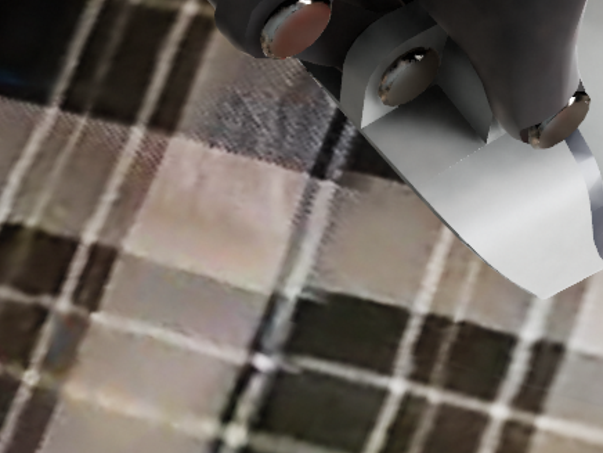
Roughly how far is the point at <226, 18> from the point at <443, 450> in the actual scene? Answer in a sentence.
The vector from the point at <226, 18> to the point at <443, 450> has a length of 10.8 cm.
How far off is the point at <210, 165> from whoever took this picture? Answer in a sentence.
Seen from the camera, the point at <210, 165> lies at a depth of 28.5 cm.
Is the point at <101, 238> more remote from the camera than the point at <289, 28>? Return a boolean.
True
What is the depth value of the point at <443, 450>? Use a full sentence.
The distance from the camera to the point at <443, 450> comes out to 25.8 cm.
Assess if the point at <226, 18> is at a larger distance from the camera than the point at <93, 104>. Return a boolean.
False
